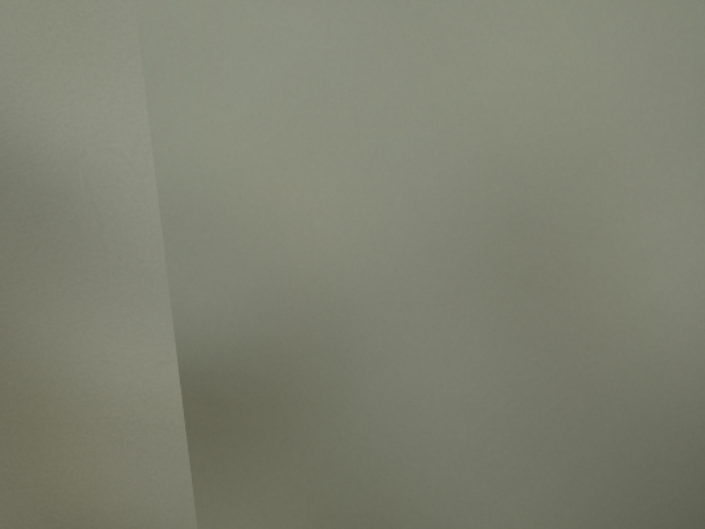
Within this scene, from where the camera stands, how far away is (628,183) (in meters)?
3.627

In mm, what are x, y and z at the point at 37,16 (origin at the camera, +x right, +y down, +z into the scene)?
(-335, -264, 3650)

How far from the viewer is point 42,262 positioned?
380.5 cm

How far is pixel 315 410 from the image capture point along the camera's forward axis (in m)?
3.842

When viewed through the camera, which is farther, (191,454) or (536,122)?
(191,454)

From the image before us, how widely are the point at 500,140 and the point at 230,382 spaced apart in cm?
44.8

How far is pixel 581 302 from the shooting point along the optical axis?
3.711 meters

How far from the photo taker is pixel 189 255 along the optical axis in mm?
3768

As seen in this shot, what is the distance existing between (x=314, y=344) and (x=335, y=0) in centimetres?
42.5

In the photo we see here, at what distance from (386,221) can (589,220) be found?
0.220m

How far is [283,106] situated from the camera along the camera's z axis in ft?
11.985

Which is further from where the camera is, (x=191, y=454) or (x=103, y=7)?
(x=191, y=454)

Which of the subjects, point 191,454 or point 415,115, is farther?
point 191,454

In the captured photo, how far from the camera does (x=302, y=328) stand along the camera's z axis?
379.0 centimetres

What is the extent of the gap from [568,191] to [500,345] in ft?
0.695

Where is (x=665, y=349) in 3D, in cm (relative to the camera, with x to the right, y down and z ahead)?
(34.0, 9.3, 372.3)

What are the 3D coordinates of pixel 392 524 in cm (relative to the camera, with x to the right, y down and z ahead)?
(4.5, 29.6, 390.2)

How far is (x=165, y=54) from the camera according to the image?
3.646 meters

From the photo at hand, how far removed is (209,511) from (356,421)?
22.2 centimetres

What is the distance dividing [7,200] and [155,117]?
8.18 inches

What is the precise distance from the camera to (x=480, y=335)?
3754 millimetres
